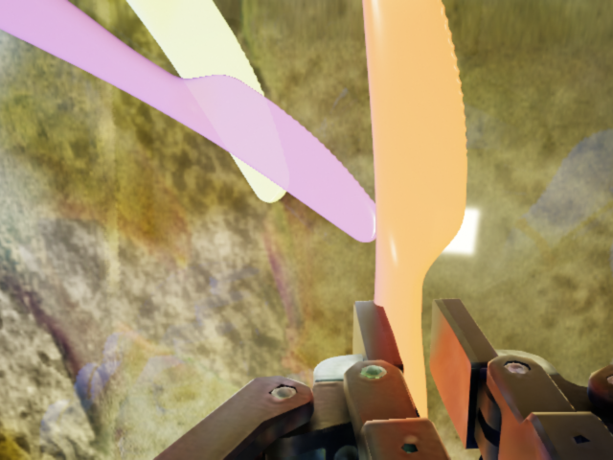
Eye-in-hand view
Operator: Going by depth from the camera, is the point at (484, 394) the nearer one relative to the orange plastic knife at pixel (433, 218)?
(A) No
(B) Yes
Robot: B
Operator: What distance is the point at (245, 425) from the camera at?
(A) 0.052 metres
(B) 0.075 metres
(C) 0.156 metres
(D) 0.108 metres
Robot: D
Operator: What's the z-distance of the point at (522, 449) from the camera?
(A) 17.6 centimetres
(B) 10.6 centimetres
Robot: B
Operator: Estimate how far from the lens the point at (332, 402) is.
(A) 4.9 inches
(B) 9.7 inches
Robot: A
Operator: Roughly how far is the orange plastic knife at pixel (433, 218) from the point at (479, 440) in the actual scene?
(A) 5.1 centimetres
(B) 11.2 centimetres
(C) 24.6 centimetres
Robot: A
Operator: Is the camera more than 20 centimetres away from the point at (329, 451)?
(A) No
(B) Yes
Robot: A
